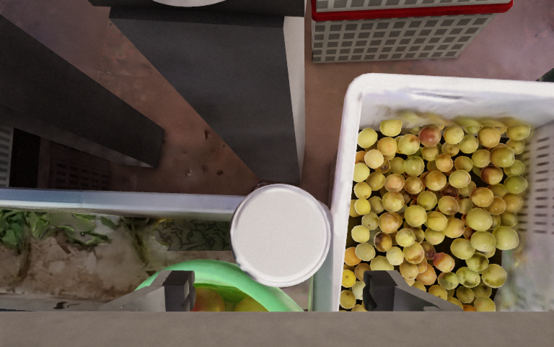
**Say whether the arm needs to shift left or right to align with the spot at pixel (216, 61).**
Left

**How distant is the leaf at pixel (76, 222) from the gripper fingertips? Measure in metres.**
~0.360 m

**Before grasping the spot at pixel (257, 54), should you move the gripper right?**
No

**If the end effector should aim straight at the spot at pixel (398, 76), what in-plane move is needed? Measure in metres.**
0.180 m right, 0.139 m up

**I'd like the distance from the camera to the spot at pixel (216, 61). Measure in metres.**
~0.310 m

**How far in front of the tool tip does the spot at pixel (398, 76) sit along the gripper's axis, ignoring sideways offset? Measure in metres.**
~0.360 m

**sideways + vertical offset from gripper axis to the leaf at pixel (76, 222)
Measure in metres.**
0.253 m left, 0.052 m down

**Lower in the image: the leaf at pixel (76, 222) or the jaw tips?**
The jaw tips

